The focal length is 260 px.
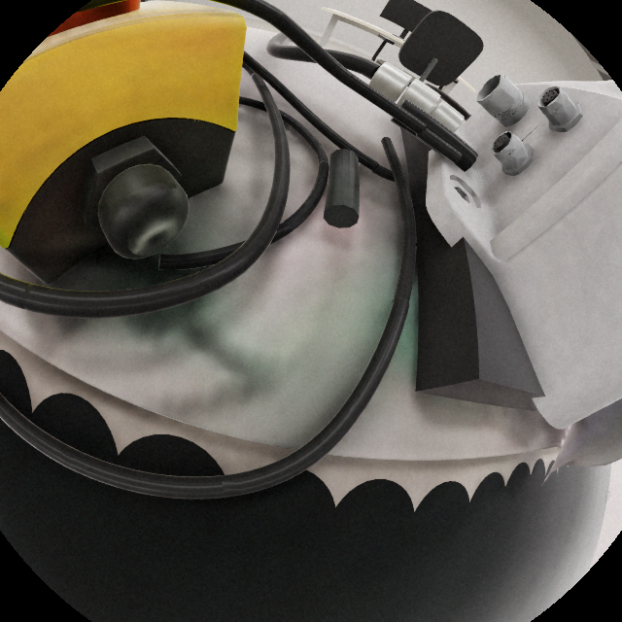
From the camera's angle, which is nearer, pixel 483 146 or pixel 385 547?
pixel 385 547

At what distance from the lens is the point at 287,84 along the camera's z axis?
131 mm

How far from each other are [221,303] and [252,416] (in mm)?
30

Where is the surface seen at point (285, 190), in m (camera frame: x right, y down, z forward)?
(-0.007, -0.035, 0.071)

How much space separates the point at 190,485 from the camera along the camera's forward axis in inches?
1.70

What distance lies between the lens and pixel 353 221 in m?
0.082

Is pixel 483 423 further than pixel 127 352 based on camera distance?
Yes

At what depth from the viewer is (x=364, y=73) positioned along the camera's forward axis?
0.096 m

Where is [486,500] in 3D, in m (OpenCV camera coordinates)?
(0.089, 0.096, 0.088)

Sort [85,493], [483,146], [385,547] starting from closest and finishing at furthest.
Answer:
[85,493] → [385,547] → [483,146]

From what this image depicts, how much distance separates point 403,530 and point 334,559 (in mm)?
30

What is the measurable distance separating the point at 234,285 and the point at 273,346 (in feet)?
0.066

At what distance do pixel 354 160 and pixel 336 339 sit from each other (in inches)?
2.63

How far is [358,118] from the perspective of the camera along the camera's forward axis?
0.453 feet

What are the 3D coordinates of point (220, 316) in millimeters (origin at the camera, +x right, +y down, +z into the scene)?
(-24, 1, 66)

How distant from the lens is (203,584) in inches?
1.74

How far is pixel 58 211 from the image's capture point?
0.037 m

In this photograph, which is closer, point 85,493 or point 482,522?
point 85,493

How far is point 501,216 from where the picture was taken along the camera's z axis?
7.5 centimetres

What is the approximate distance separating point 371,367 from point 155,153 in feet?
0.243

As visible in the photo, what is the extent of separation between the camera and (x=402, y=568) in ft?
0.211

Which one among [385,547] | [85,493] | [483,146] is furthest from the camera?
[483,146]
